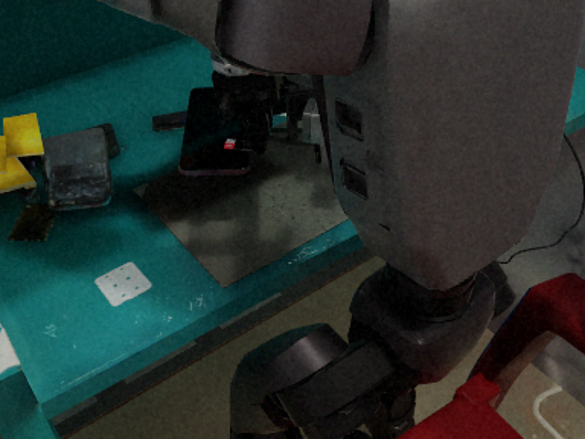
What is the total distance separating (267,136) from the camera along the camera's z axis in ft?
2.184

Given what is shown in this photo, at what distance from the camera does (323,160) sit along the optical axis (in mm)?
876

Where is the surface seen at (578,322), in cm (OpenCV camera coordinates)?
(34.3, 12.4, 78.4)

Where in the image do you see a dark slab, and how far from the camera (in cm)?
(116, 148), 88.1 cm

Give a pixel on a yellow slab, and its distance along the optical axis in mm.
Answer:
[19, 130], 864 mm

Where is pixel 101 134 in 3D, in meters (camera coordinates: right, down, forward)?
(-0.262, -0.116, 0.877)

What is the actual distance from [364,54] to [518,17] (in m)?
0.107

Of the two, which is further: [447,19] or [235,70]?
[235,70]

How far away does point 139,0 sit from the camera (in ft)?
1.342

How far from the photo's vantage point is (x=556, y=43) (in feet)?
1.562

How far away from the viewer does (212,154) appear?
2.363 ft

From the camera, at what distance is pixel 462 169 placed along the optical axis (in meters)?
0.481

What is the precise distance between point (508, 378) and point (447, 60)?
68.9 cm

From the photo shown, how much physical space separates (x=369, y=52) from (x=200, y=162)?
0.326m

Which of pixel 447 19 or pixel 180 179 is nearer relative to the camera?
pixel 447 19

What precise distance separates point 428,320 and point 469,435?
35.5cm

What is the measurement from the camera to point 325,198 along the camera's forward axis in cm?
82.3

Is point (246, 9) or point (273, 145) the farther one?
point (273, 145)

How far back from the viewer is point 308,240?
0.769m
